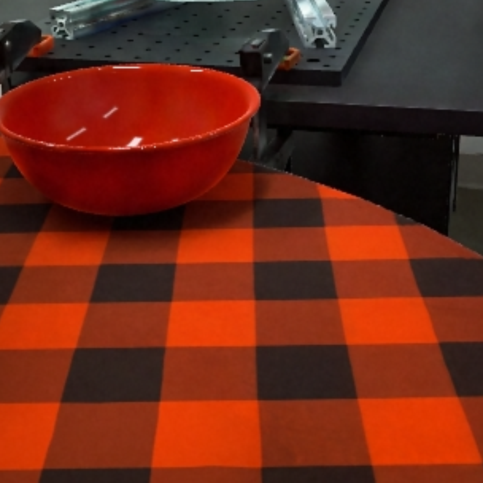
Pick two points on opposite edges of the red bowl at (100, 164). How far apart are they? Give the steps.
Physical size ≈ 13.7 cm
Edges: (3, 139), (244, 139)
Apparent size = 244 - 3 = 241 px
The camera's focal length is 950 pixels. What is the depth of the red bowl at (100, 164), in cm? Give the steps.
Depth = focal length × physical size / apparent size = 950 × 13.7 / 241 = 54.0 cm
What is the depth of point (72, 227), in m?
0.543
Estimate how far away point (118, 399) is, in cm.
38.9
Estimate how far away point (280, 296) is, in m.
0.463
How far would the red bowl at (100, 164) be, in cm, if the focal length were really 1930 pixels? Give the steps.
Depth = focal length × physical size / apparent size = 1930 × 13.7 / 241 = 109.7 cm
